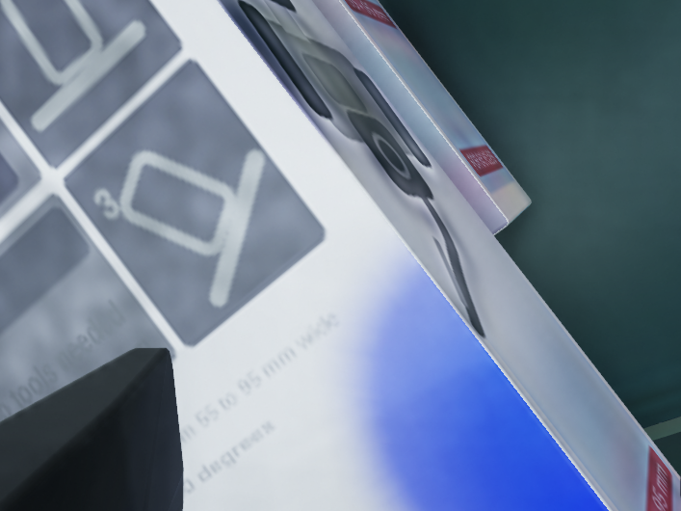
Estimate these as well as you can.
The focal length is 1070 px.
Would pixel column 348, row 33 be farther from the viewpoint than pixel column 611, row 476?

yep

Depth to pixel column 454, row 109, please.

18.1 cm

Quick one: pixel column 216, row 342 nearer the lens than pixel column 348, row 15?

yep

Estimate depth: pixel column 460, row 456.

11.5 cm

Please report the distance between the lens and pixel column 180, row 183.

12.0 cm

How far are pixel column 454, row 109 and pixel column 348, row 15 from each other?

3.5 cm

